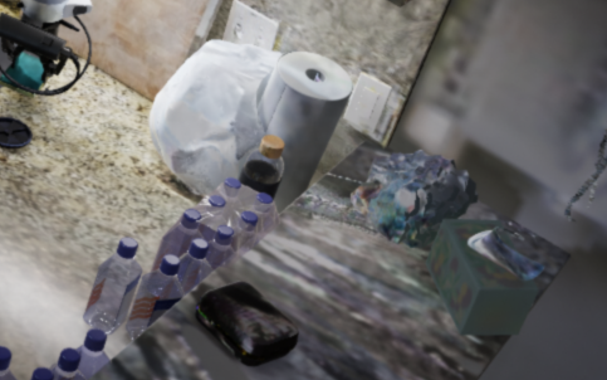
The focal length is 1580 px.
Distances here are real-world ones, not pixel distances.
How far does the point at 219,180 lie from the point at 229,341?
57.3 cm

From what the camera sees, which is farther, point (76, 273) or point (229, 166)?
point (229, 166)

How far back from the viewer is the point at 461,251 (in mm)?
2760

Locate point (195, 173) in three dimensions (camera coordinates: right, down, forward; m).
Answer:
(-0.205, -0.032, 3.008)

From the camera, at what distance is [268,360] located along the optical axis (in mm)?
2512

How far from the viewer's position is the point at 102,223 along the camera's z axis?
288.5 cm

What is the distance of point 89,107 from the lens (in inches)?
124.39

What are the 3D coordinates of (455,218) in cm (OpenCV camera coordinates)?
(27.8, 5.2, 289.1)

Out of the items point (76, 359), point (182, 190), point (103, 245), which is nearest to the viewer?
point (76, 359)

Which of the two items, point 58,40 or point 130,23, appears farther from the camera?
point 130,23

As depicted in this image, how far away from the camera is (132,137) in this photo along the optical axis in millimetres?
3124

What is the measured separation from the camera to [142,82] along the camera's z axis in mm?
3238

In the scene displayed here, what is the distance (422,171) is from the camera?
9.396 ft

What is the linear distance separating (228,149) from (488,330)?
0.615 metres

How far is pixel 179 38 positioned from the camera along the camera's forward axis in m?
3.179

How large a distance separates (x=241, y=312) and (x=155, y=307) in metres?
0.163

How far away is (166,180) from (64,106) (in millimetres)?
270
